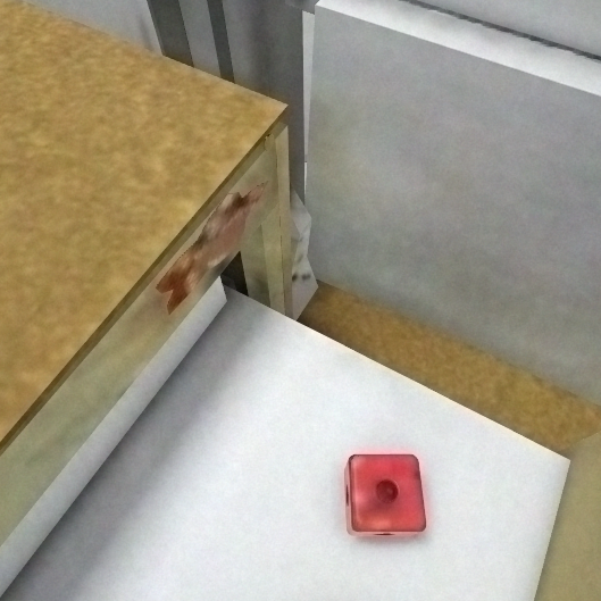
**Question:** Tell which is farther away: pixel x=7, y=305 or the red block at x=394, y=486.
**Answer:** The red block at x=394, y=486.

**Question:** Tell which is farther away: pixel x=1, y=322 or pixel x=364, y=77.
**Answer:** Pixel x=364, y=77.

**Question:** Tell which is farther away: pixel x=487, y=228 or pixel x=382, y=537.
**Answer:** Pixel x=487, y=228.

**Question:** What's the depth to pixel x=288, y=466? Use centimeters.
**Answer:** 24.4cm.

